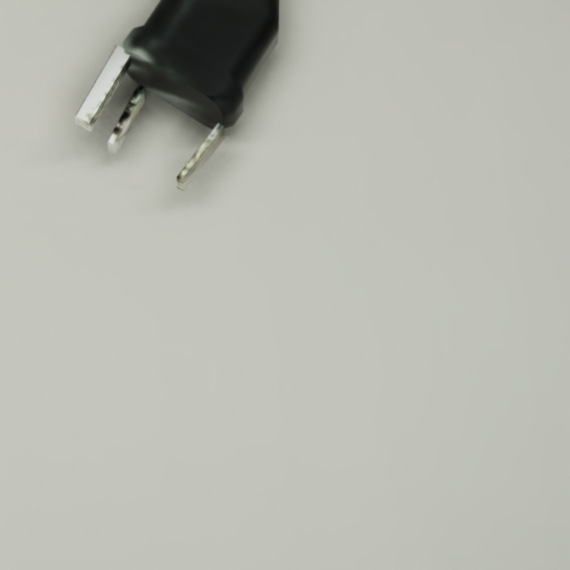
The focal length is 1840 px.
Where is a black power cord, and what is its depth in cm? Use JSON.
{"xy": [162, 59], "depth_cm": 42.2}
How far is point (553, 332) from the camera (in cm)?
41.1
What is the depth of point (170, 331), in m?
0.417
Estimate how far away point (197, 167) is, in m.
0.421
